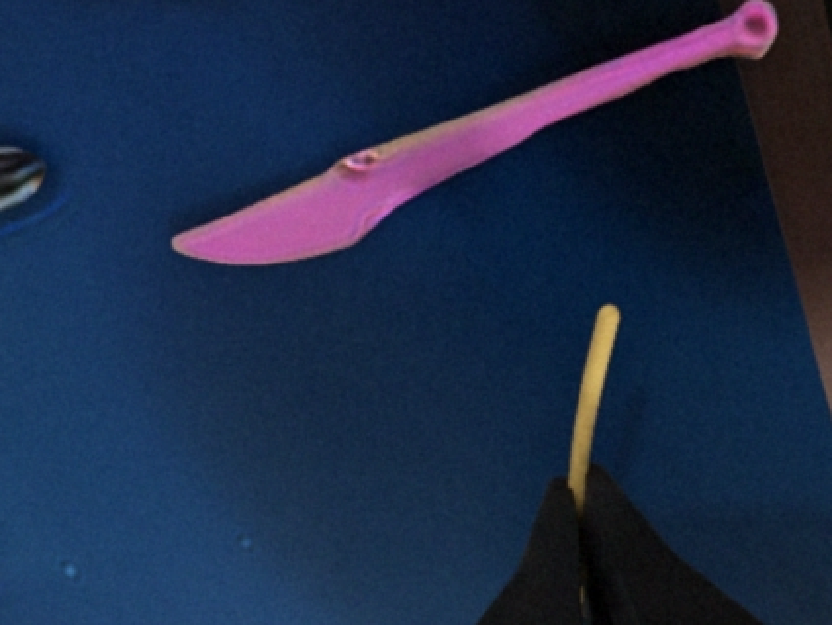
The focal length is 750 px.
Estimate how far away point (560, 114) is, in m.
0.123
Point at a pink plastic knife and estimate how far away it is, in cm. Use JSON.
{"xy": [323, 206], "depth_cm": 13.0}
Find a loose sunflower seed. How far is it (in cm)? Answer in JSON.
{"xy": [6, 181], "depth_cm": 12.5}
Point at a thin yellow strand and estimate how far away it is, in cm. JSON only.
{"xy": [596, 371], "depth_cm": 10.7}
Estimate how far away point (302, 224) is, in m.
0.131
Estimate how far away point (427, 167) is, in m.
0.127
